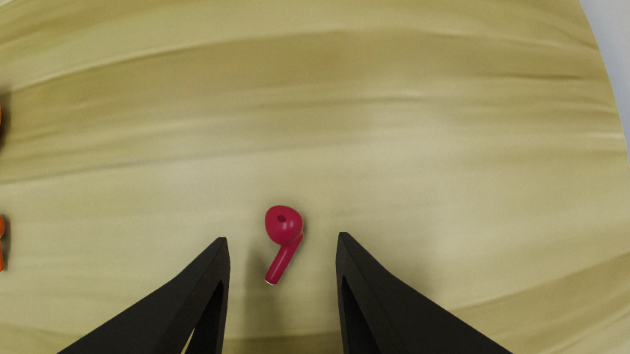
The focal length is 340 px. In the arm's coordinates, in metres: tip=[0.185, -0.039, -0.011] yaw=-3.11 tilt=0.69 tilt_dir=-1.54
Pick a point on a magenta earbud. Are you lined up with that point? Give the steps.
Magenta earbud: pixel (280, 220)
Going straight down, the gripper lands at: (283, 246)
Offset right in the image: about -0.001 m
Offset up in the image: about 0.010 m
Image right, in the arm's axes = (cos(yaw), sin(yaw)) = (cos(-3.11), sin(-3.11)) = (-1.000, -0.032)
Image up, in the arm's axes = (-sin(yaw), cos(yaw)) = (0.032, -1.000)
Move = offset right * image right + offset up * image up = -0.001 * (-1.000, -0.032) + 0.010 * (0.032, -1.000) = (0.001, -0.010) m
New position = tip + move = (0.185, -0.039) + (0.001, -0.010) = (0.186, -0.049) m
Distance to move = sqrt(0.001^2 + (-0.010)^2) = 0.010 m
Lined up (within 0.02 m)? 0.010 < 0.02, so yes
